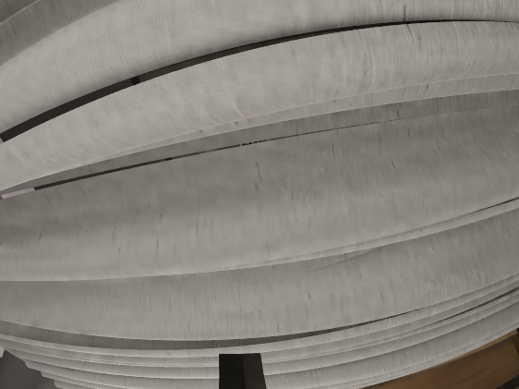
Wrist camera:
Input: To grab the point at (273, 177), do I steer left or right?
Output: right
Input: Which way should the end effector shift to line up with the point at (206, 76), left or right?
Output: left
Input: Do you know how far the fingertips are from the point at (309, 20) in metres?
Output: 0.183
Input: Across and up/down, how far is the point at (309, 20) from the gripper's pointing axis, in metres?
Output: 0.047 right, then 0.154 up
